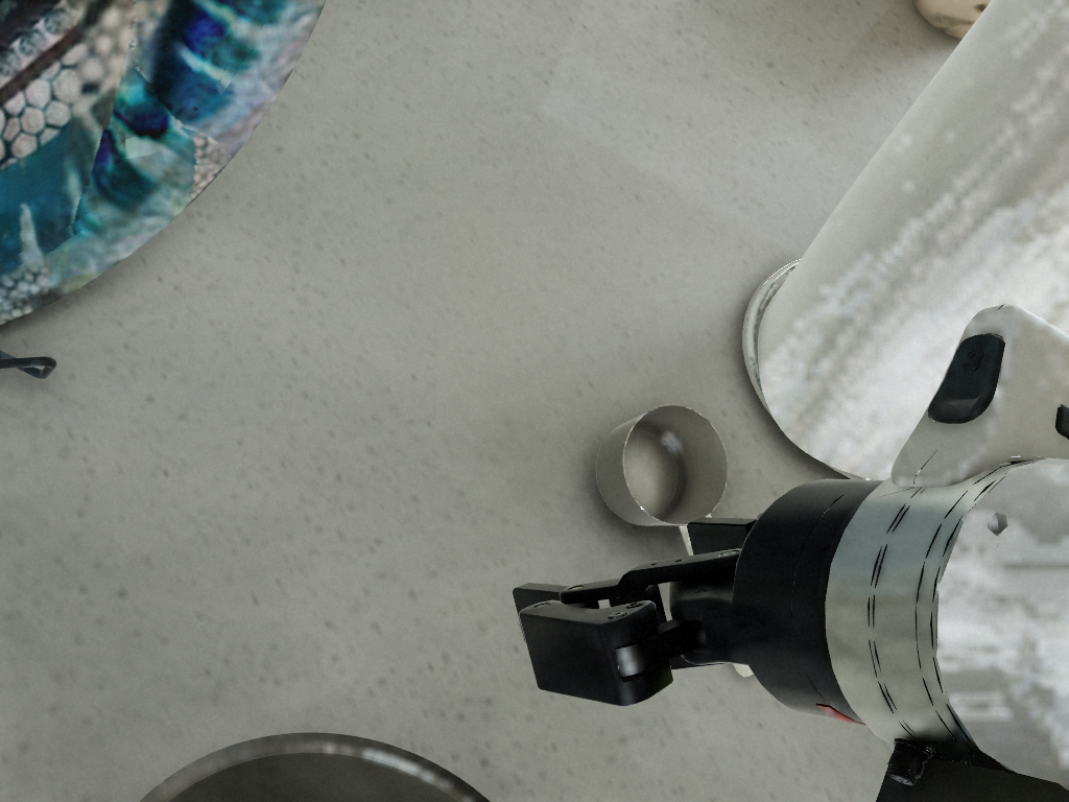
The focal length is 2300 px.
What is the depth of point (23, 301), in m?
0.98
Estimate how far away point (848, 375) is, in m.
1.03
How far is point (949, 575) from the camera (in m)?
0.61
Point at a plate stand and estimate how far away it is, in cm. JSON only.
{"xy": [10, 361], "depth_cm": 93.3}
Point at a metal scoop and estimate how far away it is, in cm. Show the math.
Position in the image: (667, 447)
Edge pixels: (606, 436), (721, 498)
Apparent size = sqrt((721 - 606)^2 + (498 - 436)^2) = 131 px
True size: about 5.7 cm
Depth = focal length * true size / apparent size = 2300 * 5.7 / 131 = 100.1 cm
